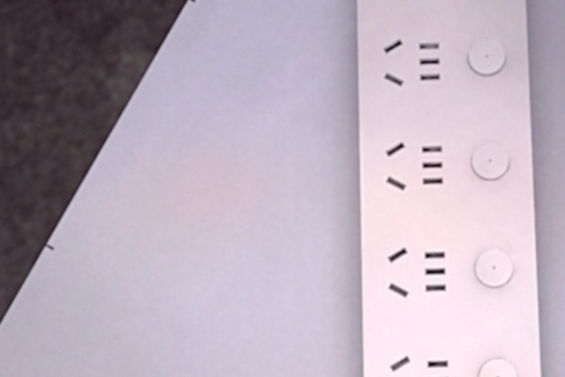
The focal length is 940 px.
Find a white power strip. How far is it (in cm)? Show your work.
Location: (456, 208)
Endpoints: (361, 247), (535, 244)
Apparent size = sqrt((535 - 361)^2 + (247 - 244)^2) = 174 px
Physical size ≈ 6.7 cm
Distance from the camera = focal length * physical size / apparent size = 940 * 6.7 / 174 = 36.2 cm
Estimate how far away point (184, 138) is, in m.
0.403
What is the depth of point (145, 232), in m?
0.398
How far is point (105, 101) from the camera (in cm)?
108.0
